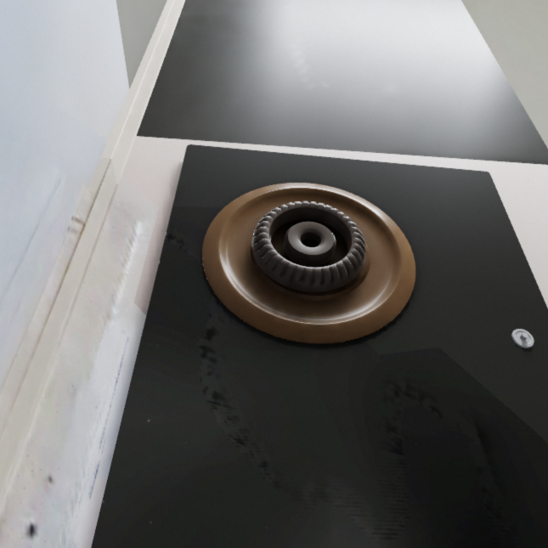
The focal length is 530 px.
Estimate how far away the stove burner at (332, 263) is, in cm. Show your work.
Actual size ≈ 22.1 cm
Edges: (203, 263), (415, 263)
Apparent size = 415 − 203 = 212 px
Depth = focal length × actual size ÷ apparent size = 530 × 22.1 ÷ 212 = 55.2 cm
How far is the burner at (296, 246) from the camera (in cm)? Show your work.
Actual size ≈ 11.7 cm
Edges: (252, 246), (366, 246)
Apparent size = 366 − 252 = 114 px
Depth = focal length × actual size ÷ apparent size = 530 × 11.7 ÷ 114 = 54.4 cm
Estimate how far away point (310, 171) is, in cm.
66.5
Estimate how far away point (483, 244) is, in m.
0.613
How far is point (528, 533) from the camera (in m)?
0.392
